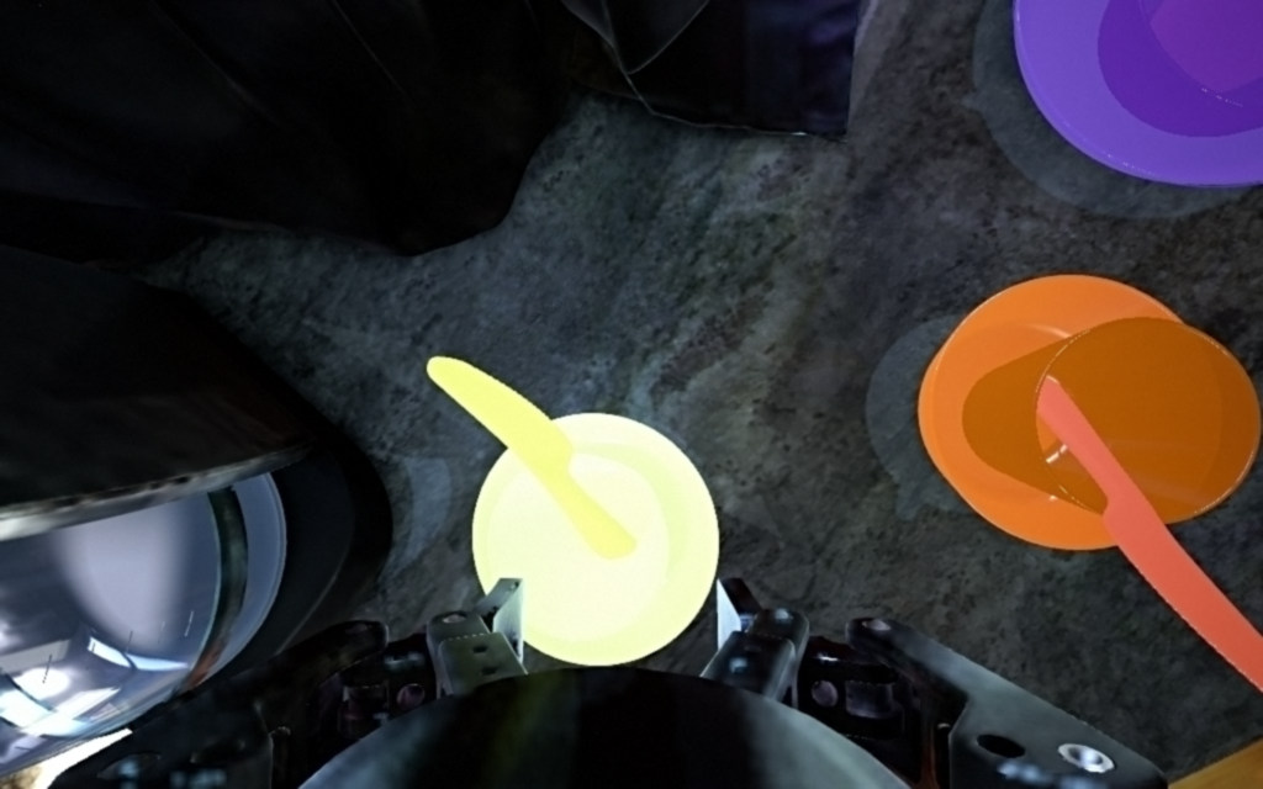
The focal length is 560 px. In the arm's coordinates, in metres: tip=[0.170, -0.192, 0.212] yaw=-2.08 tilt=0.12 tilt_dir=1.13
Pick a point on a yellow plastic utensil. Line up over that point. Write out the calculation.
Yellow plastic utensil: pixel (505, 402)
Spot straight below the gripper: (655, 527)
Gap right in the image ≈ -0.044 m
Gap up in the image ≈ 0.064 m
Image right, in the arm's axes = (cos(yaw), sin(yaw)) = (cos(-2.08), sin(-2.08)) = (-0.487, -0.873)
Image up, in the arm's axes = (-sin(yaw), cos(yaw)) = (0.873, -0.487)
Move = gap right × image right + gap up × image up = -0.044 × (-0.487, -0.873) + 0.064 × (0.873, -0.487) = (0.077, 0.007) m
New position = tip + move = (0.170, -0.192) + (0.077, 0.007) = (0.247, -0.185) m
Length of the move = √(0.077² + 0.007²) = 0.077 m
Lined up before the move (within 0.02 m)? 0.077 ≥ 0.02, so no
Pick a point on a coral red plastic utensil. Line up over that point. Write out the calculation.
Coral red plastic utensil: pixel (1137, 524)
Spot straight below the gripper: (655, 527)
Gap right in the image ≈ 0.179 m
Gap up in the image ≈ 0.021 m
Image right, in the arm's axes = (cos(yaw), sin(yaw)) = (cos(-2.08), sin(-2.08)) = (-0.487, -0.873)
Image up, in the arm's axes = (-sin(yaw), cos(yaw)) = (0.873, -0.487)
Move = gap right × image right + gap up × image up = 0.179 × (-0.487, -0.873) + 0.021 × (0.873, -0.487) = (-0.069, -0.166) m
New position = tip + move = (0.170, -0.192) + (-0.069, -0.166) = (0.101, -0.358) m
Length of the move = √((-0.069)² + (-0.166)²) = 0.180 m
Lined up before the move (within 0.02 m)? 0.180 ≥ 0.02, so no
